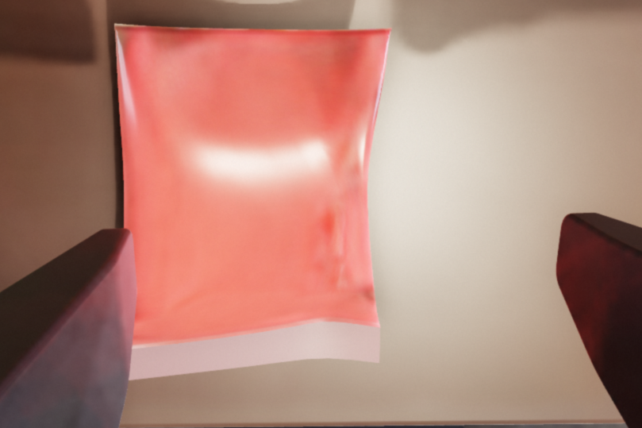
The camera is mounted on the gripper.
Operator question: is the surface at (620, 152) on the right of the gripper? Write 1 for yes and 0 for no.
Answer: 1
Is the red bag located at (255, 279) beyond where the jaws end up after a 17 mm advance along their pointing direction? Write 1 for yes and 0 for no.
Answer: 1
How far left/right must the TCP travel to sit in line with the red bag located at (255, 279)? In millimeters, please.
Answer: 12 left
